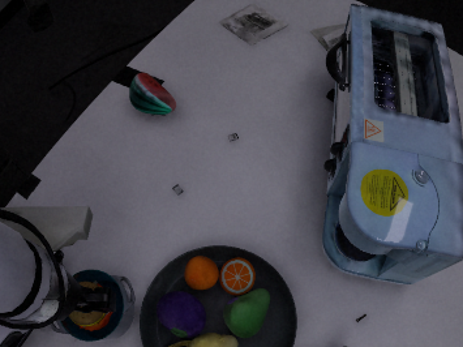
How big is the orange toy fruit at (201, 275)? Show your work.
True span ~ 5.4 cm
Edge pixels: (201, 255), (201, 289)
Apparent span = 289 - 255 = 34 px
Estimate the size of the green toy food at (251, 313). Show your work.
True span ~ 7.2 cm
Edge pixels: (225, 324), (268, 306)
Apparent span = sqrt((268 - 225)**2 + (324 - 306)**2) = 47 px
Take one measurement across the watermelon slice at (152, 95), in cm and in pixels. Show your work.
True span ~ 6.9 cm
Edge pixels: (138, 110), (162, 86)
Apparent span = sqrt((162 - 138)**2 + (110 - 86)**2) = 34 px
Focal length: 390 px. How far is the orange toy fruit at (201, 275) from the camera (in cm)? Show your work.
Distance = focal length * true span / apparent span = 390 * 5.4 / 34 = 61.9 cm
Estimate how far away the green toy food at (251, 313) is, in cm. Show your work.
Distance = focal length * true span / apparent span = 390 * 7.2 / 47 = 59.7 cm
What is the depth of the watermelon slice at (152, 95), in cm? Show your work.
Distance = focal length * true span / apparent span = 390 * 6.9 / 34 = 79.1 cm
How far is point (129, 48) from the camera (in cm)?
187.0
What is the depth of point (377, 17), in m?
0.58
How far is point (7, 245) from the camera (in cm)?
29.0
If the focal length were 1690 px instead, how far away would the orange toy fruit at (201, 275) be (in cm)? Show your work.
Distance = focal length * true span / apparent span = 1690 * 5.4 / 34 = 268.4 cm
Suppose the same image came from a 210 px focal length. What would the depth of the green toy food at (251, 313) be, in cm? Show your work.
Distance = focal length * true span / apparent span = 210 * 7.2 / 47 = 32.2 cm
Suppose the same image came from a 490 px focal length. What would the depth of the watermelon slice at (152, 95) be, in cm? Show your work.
Distance = focal length * true span / apparent span = 490 * 6.9 / 34 = 99.4 cm
